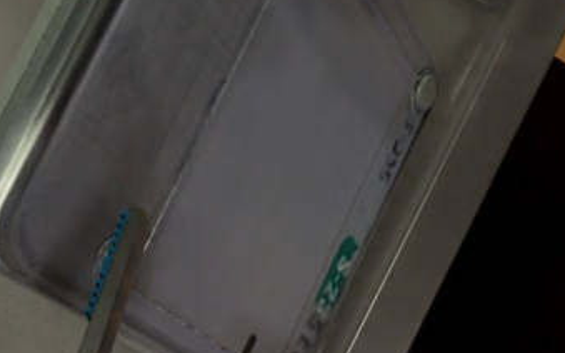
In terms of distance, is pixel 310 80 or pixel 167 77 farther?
pixel 310 80

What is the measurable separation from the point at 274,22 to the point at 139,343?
166 mm

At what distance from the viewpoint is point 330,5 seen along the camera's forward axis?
57.1cm

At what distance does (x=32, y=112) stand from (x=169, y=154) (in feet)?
0.275

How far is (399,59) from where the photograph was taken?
64.7 centimetres

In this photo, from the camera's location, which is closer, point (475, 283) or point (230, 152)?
point (230, 152)

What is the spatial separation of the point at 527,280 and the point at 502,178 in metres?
0.221

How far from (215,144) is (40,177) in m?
0.112

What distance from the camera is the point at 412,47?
659 mm

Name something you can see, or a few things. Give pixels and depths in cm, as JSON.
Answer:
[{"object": "grey rectangular container", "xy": [120, 104], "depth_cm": 45.6}]

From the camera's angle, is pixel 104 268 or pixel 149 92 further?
pixel 149 92

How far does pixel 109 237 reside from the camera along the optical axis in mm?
471

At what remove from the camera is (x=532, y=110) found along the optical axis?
1.264m

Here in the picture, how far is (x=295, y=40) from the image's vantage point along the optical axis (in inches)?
21.73

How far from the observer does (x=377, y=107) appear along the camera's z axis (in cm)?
64.1

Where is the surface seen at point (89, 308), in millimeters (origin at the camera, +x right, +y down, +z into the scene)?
(-73, 50, 409)

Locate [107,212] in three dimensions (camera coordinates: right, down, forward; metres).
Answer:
(-0.075, 0.015, 0.466)

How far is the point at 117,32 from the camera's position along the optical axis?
44.3 centimetres
